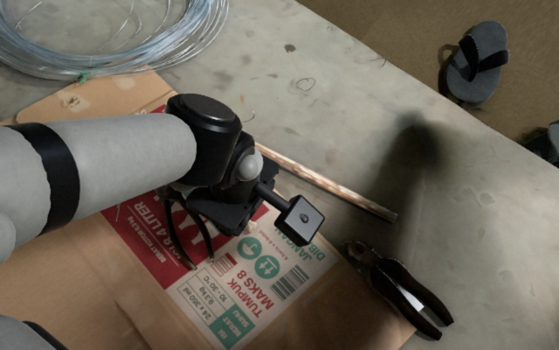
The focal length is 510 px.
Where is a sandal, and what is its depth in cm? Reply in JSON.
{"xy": [480, 48], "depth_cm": 111.6}
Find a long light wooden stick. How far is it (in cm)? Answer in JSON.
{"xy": [332, 185], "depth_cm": 71.3}
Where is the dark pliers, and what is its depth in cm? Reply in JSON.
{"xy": [166, 190], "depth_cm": 68.4}
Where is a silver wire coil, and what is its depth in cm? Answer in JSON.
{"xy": [20, 45], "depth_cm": 80.1}
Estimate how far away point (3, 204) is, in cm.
24.3
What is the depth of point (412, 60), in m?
1.111
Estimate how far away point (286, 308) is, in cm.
62.1
